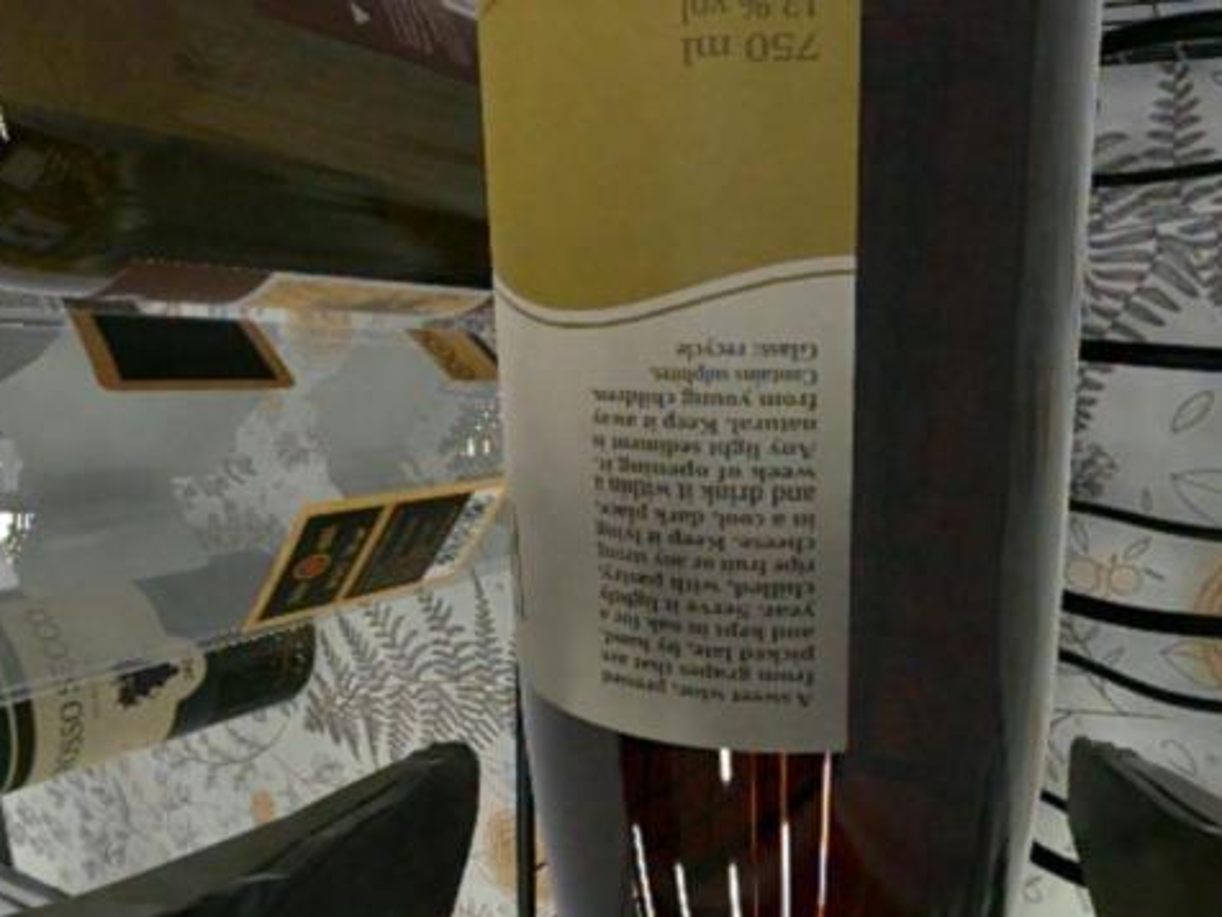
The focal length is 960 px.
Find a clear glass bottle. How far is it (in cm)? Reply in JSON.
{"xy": [16, 553], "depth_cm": 17.0}
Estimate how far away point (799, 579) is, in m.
0.100
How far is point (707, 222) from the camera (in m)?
0.093
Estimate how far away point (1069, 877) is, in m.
0.150
